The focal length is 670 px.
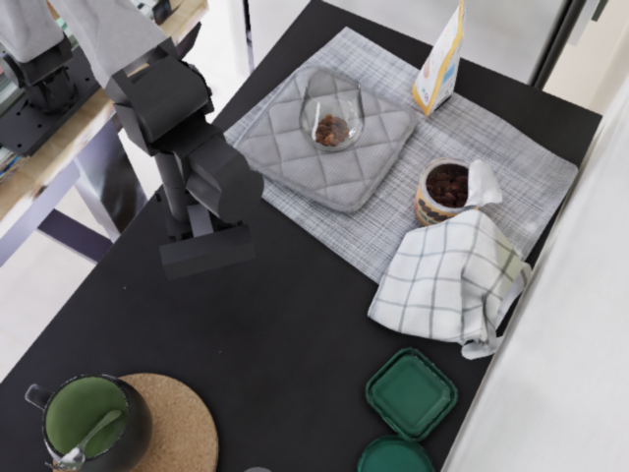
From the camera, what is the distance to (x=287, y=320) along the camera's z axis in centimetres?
84.5

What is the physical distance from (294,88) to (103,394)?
51.5cm

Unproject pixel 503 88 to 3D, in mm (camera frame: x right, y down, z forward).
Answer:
(290, -227, 1031)

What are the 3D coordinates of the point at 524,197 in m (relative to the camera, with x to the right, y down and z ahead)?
(0.292, -0.054, 0.935)

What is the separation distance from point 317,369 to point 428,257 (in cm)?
19.7

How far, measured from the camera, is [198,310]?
0.850 m

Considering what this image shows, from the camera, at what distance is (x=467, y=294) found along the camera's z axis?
81.7 centimetres

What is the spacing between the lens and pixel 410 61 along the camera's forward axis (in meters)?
1.055

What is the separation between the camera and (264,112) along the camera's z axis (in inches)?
38.99

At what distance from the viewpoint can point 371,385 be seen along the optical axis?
2.640ft

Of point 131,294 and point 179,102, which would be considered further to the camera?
point 131,294

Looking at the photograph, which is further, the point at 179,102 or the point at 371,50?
the point at 371,50

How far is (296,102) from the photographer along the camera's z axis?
0.996 m

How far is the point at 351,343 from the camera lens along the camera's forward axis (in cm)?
83.1

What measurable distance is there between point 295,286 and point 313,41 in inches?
16.85

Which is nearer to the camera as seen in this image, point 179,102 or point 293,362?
point 179,102

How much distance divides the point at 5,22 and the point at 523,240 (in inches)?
27.38
